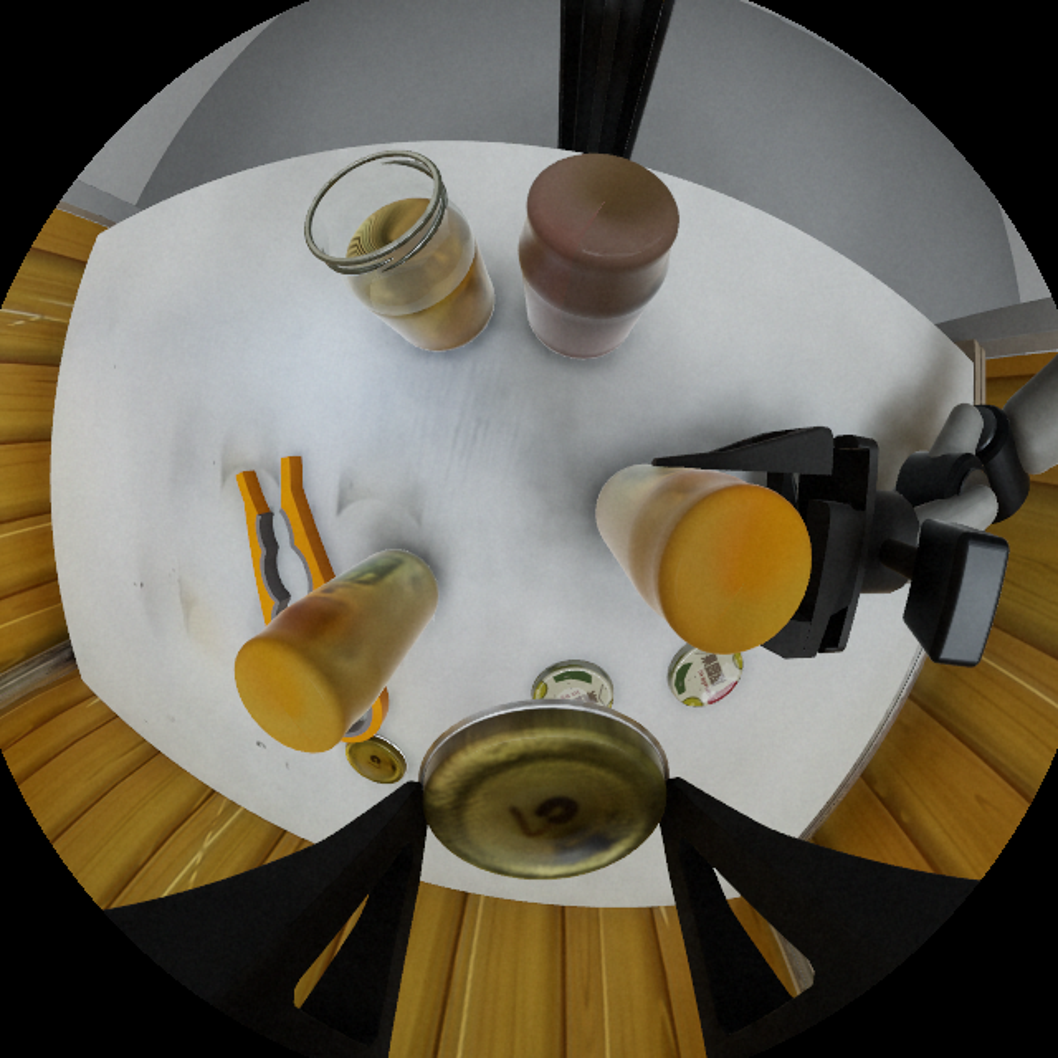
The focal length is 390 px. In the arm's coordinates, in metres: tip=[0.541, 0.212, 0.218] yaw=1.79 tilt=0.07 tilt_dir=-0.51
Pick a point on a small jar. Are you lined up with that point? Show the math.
Small jar: at (620, 228)
Where the gripper would land: (547, 579)
Error right in the image ≈ 0.024 m
Error up in the image ≈ 0.153 m
Image right, in the arm's axes = (cos(yaw), sin(yaw)) = (cos(1.79), sin(1.79)) = (-0.217, 0.976)
Image up, in the arm's axes = (-sin(yaw), cos(yaw)) = (-0.976, -0.217)
Move = error right × image right + error up × image up = 0.024 × (-0.217, 0.976) + 0.153 × (-0.976, -0.217) = (-0.155, -0.010) m
Target = tip + move = (0.541, 0.212) + (-0.155, -0.010) = (0.386, 0.202) m
Distance to move = √((-0.155)² + (-0.010)²) = 0.155 m
Lined up (within 0.02 m)? 0.155 ≥ 0.02, so no
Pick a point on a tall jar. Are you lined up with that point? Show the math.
Tall jar: at (275, 678)
Where the gripper would land: (547, 579)
Error right in the image ≈ -0.095 m
Error up in the image ≈ 0.004 m
Image right, in the arm's axes = (cos(yaw), sin(yaw)) = (cos(1.79), sin(1.79)) = (-0.217, 0.976)
Image up, in the arm's axes = (-sin(yaw), cos(yaw)) = (-0.976, -0.217)
Move = error right × image right + error up × image up = -0.095 × (-0.217, 0.976) + 0.004 × (-0.976, -0.217) = (0.017, -0.094) m
Target = tip + move = (0.541, 0.212) + (0.017, -0.094) = (0.558, 0.118) m
Distance to move = √(0.017² + (-0.094)²) = 0.096 m
Lined up (within 0.02 m)? 0.096 ≥ 0.02, so no
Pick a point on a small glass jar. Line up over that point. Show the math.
Small glass jar: at (379, 228)
Where the gripper would land: (547, 579)
Error right in the image ≈ -0.071 m
Error up in the image ≈ 0.181 m
Image right, in the arm's axes = (cos(yaw), sin(yaw)) = (cos(1.79), sin(1.79)) = (-0.217, 0.976)
Image up, in the arm's axes = (-sin(yaw), cos(yaw)) = (-0.976, -0.217)
Move = error right × image right + error up × image up = -0.071 × (-0.217, 0.976) + 0.181 × (-0.976, -0.217) = (-0.161, -0.109) m
Target = tip + move = (0.541, 0.212) + (-0.161, -0.109) = (0.380, 0.103) m
Distance to move = √((-0.161)² + (-0.109)²) = 0.194 m
Lined up to begin with (within 0.02 m)? 0.194 ≥ 0.02, so no
